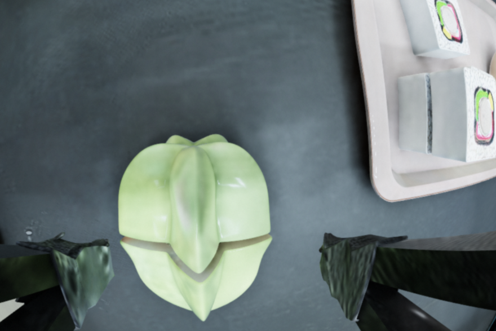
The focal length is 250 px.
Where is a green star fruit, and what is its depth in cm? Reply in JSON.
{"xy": [186, 177], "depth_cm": 6.1}
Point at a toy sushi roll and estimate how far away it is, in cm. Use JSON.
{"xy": [464, 96], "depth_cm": 5.8}
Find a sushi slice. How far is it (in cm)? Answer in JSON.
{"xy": [440, 15], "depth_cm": 7.5}
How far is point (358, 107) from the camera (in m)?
0.103
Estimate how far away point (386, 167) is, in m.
0.094
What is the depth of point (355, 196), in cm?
10.8
